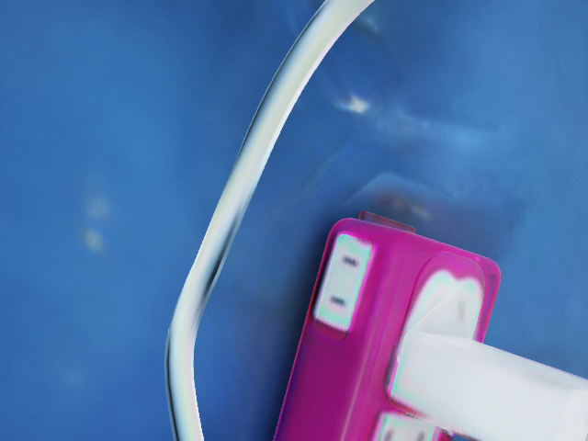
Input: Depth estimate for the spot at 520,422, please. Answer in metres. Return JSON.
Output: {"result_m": 0.22}
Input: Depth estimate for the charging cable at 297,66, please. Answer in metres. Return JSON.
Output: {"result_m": 0.15}
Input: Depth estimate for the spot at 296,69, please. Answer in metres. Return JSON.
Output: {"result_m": 0.15}
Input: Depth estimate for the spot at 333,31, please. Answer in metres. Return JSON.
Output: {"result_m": 0.14}
